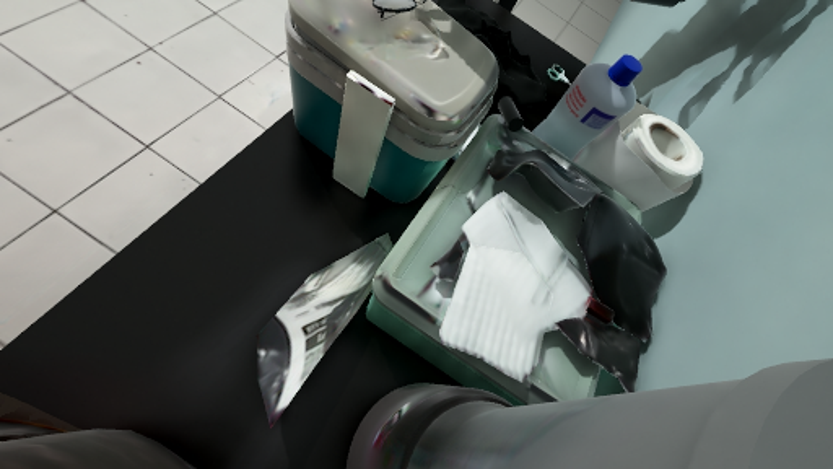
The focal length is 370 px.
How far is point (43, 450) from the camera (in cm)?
23.7
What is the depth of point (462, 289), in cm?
36.5
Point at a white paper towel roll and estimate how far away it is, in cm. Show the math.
Pixel: (640, 162)
Opposite edges: (606, 129), (688, 188)
Span in pixels = √((688 − 606)² + (188 − 129)²) = 101 px
Real span ≈ 13.2 cm
Distance = focal length × real span / span in pixels = 370 × 13.2 / 101 = 48.4 cm
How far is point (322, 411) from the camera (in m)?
0.424
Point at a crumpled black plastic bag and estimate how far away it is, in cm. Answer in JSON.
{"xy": [609, 253], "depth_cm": 42.8}
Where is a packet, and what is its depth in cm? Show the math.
Pixel: (331, 297)
Opposite edges: (288, 300), (338, 336)
Span in pixels = √((338 − 288)² + (336 − 300)²) = 62 px
Real span ≈ 7.2 cm
Distance = focal length × real span / span in pixels = 370 × 7.2 / 62 = 43.0 cm
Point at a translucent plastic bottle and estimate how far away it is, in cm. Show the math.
Pixel: (576, 127)
Opposite edges: (564, 93), (607, 128)
Span in pixels = √((607 − 564)² + (128 − 93)²) = 55 px
Real span ≈ 7.6 cm
Distance = focal length × real span / span in pixels = 370 × 7.6 / 55 = 51.1 cm
